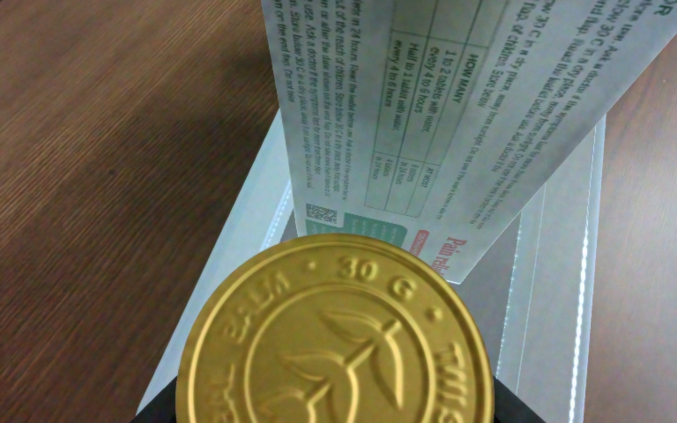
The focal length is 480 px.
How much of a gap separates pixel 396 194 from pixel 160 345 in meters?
0.175

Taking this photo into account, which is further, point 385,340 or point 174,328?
point 174,328

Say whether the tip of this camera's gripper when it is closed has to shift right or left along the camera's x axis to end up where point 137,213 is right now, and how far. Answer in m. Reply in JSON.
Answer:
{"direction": "left", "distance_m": 0.109}

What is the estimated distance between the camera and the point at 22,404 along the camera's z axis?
0.218 metres

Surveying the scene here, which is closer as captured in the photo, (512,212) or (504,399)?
(504,399)

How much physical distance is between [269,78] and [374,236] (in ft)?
0.692

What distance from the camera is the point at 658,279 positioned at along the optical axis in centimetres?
25.4

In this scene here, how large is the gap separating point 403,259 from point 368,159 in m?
0.032

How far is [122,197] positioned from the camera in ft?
0.876

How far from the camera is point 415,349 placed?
6.1cm

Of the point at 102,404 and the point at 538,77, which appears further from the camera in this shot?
the point at 102,404

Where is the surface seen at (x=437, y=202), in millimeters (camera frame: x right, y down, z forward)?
(21, -2, 102)

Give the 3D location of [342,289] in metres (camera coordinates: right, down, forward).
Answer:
(0.001, 0.010, 0.064)

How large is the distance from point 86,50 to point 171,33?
55mm

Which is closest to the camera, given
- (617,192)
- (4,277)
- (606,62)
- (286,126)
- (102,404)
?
(606,62)

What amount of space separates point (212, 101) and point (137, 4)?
105mm

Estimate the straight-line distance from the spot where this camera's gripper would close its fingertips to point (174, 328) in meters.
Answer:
0.166

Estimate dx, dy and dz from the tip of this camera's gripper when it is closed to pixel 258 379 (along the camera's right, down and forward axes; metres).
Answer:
(-0.009, -0.009, -0.034)

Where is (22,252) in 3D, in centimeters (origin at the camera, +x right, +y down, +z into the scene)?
(-16.4, 2.1, 25.1)

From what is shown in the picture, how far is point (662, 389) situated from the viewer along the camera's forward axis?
0.229 m

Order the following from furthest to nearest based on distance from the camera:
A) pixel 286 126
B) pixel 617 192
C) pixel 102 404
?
1. pixel 617 192
2. pixel 102 404
3. pixel 286 126

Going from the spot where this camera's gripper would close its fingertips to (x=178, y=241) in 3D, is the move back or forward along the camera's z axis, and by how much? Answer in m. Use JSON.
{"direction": "forward", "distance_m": 0.164}

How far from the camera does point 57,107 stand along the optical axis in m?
0.294

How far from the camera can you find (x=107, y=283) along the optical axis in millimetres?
245

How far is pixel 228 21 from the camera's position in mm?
331

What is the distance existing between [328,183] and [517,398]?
0.185 feet

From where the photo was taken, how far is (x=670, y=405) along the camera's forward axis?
0.741 ft
